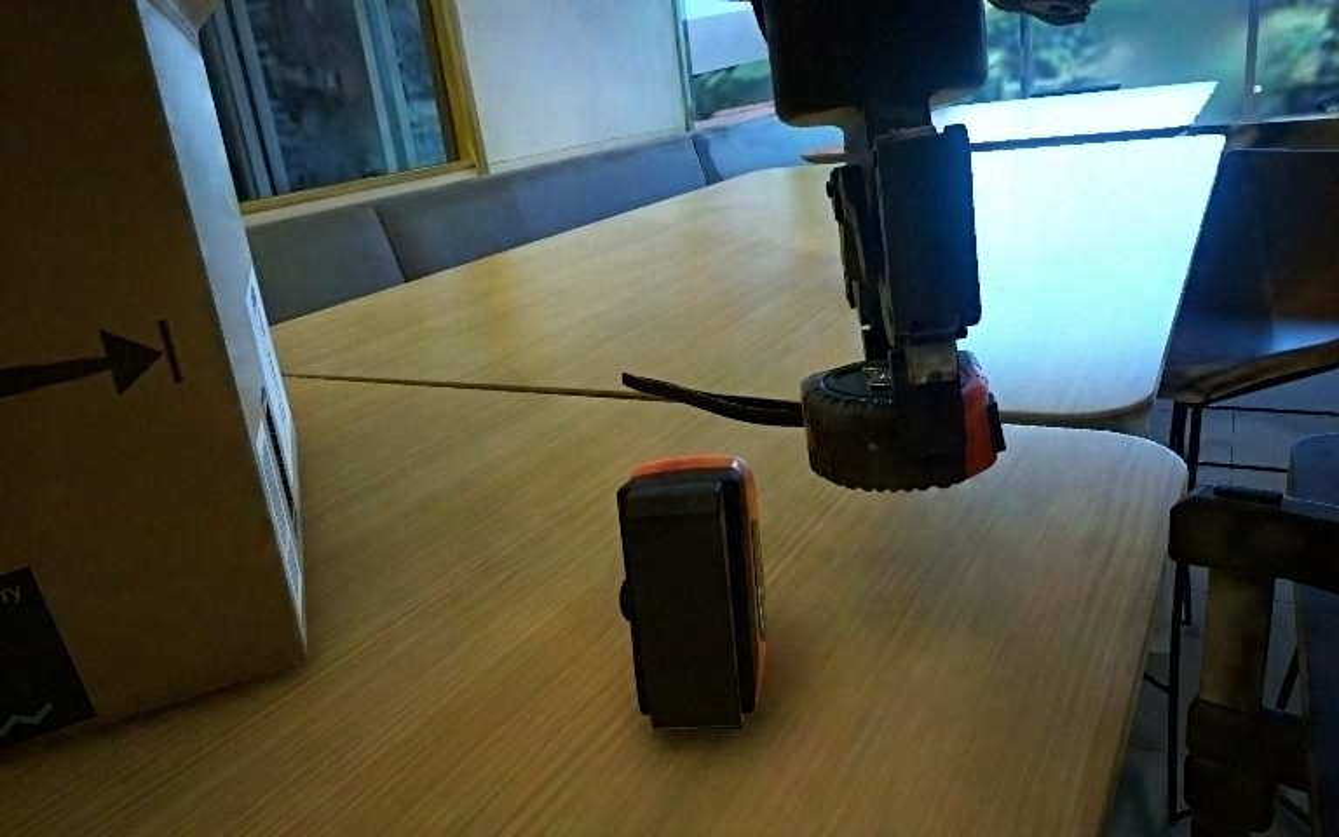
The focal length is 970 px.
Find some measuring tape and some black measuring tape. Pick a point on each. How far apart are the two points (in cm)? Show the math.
Measuring tape: pixel (663, 517), depth ≈ 29.0 cm
Black measuring tape: pixel (853, 454), depth ≈ 33.9 cm
Offset in the image plane ≈ 6.8 cm
Depth offset = 33.9 - 29.0 = 4.9 cm
Straight-line distance = √(offset in the image plane² + depth offset²) = √(6.8² + 4.9²) = 8.4 cm
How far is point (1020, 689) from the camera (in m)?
0.317
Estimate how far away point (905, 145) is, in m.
0.280
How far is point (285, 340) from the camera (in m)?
1.014
